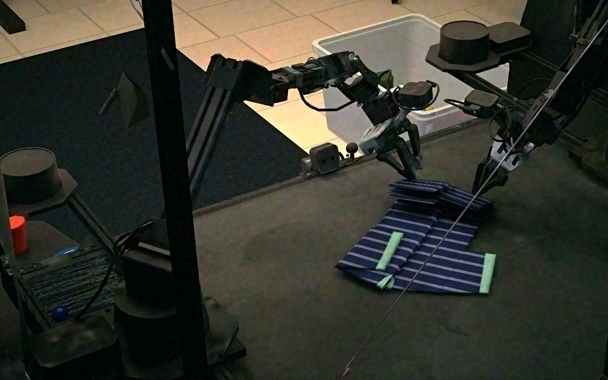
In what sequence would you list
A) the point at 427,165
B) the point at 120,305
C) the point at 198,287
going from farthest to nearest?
the point at 427,165 → the point at 120,305 → the point at 198,287

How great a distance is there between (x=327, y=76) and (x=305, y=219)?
26.0 cm

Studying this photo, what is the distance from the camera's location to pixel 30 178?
6.737ft

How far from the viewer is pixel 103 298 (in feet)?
6.153

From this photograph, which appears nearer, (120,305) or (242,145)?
(120,305)

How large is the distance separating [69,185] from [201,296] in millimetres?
528

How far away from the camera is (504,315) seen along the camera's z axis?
1.799 meters

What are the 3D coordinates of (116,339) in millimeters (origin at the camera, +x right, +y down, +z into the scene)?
(-258, 206, 1655)

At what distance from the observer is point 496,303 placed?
1.827 m

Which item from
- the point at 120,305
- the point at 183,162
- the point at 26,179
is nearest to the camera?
the point at 183,162

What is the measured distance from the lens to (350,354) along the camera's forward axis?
5.692 feet

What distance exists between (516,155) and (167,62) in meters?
1.051

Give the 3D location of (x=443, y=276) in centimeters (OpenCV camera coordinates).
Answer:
(21.9, 13.6, 188.2)

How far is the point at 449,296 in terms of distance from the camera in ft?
6.055

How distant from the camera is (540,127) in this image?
6.250 ft

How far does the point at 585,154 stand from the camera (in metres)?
2.140

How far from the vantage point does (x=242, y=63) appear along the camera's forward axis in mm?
1713

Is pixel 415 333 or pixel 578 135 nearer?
pixel 415 333

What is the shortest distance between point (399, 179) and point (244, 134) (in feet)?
5.935

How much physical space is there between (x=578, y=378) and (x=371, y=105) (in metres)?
0.609

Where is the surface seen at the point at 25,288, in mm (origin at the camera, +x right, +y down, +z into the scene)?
(-435, 154, 1874)

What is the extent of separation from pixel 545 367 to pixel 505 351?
6.5 centimetres

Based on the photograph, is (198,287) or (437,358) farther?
(437,358)
